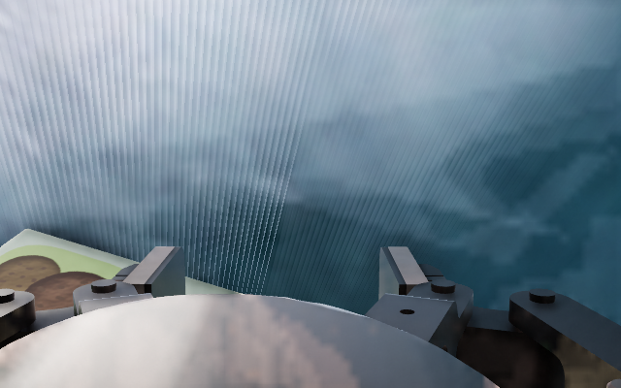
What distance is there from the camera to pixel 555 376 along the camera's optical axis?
13.6 cm

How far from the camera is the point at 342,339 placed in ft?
0.17

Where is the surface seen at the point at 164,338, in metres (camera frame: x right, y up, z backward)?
(-0.010, -0.010, -0.049)

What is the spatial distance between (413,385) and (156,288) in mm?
117

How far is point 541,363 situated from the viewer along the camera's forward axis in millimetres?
135

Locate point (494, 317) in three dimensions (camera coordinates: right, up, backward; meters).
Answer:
(0.037, -0.025, -0.144)

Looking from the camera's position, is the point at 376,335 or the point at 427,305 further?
the point at 427,305

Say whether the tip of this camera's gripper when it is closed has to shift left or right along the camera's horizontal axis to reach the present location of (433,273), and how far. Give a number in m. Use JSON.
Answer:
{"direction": "right", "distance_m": 0.037}

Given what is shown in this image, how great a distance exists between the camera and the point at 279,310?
56mm

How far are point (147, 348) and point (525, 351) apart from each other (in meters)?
0.10

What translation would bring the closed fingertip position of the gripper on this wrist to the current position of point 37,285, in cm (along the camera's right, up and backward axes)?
(-7.6, -0.4, -3.2)

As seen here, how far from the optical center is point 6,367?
0.168ft

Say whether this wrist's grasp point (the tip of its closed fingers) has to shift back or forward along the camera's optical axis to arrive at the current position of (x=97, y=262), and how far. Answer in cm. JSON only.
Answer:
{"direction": "forward", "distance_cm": 4.7}

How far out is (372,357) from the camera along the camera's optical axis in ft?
0.17

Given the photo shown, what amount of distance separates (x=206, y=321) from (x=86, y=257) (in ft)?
0.64

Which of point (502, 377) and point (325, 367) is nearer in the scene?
point (325, 367)

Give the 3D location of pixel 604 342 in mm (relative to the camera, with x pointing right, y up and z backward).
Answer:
(48, -24, -117)

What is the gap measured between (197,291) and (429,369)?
18.2cm

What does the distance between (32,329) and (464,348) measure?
0.272ft

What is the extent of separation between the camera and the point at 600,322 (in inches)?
4.98

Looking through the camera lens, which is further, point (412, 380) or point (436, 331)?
point (436, 331)

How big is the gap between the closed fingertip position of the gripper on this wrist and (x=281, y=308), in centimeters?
13.2

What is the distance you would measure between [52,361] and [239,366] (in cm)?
1.4

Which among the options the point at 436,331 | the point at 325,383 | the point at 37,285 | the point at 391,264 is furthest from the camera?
the point at 37,285

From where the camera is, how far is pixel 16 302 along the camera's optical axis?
138mm

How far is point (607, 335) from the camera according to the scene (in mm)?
120

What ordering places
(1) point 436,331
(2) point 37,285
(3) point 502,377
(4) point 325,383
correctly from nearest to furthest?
1. (4) point 325,383
2. (1) point 436,331
3. (3) point 502,377
4. (2) point 37,285
